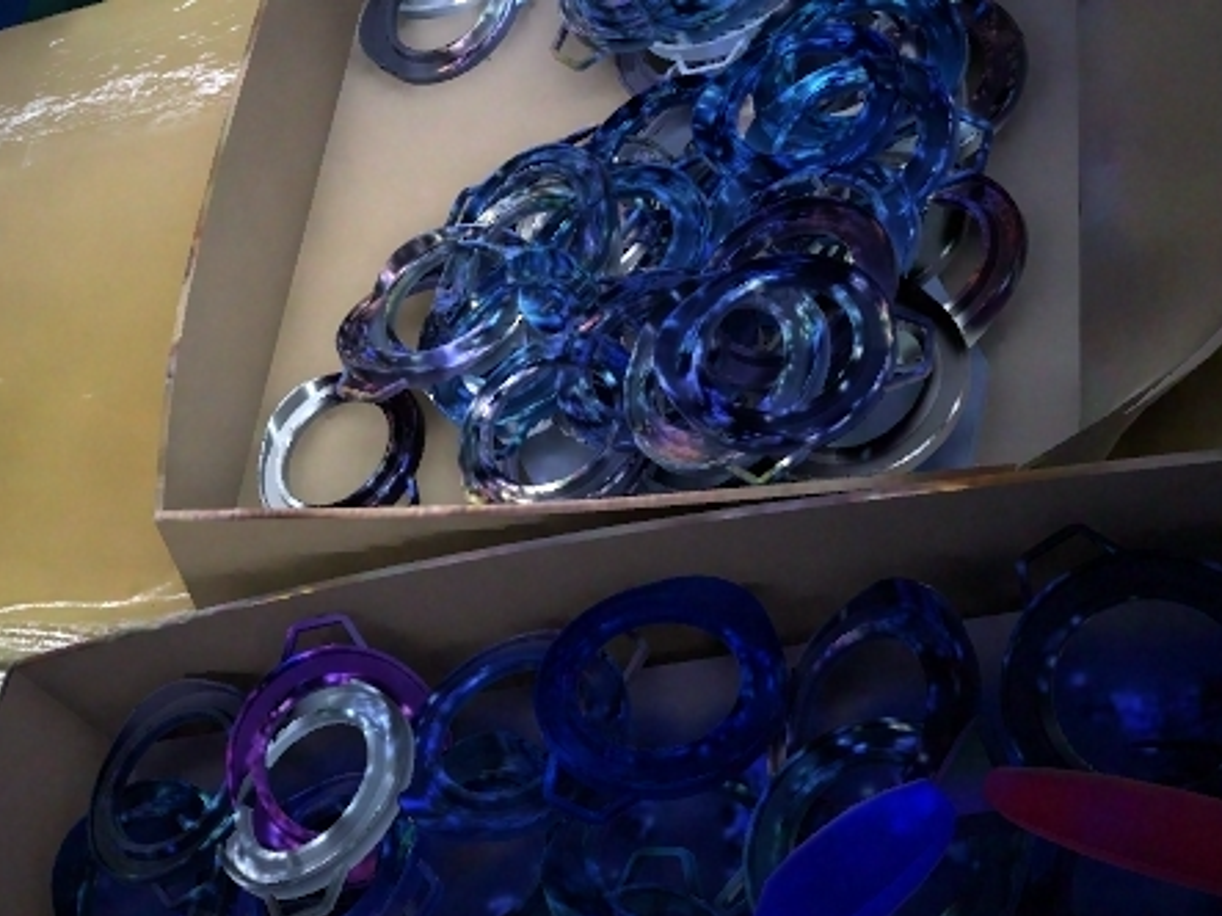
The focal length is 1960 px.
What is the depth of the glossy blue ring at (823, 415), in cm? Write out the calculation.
True size ≈ 7.1 cm
Edge pixels: (687, 420), (879, 284)
Size in the image = √((879 - 687)² + (420 - 284)²) = 235 px
Distance = focal length · true size / size in the image = 1960 · 7.1 / 235 = 59.2 cm
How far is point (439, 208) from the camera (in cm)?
76.9
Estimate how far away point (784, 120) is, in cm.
67.1
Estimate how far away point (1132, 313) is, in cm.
57.9
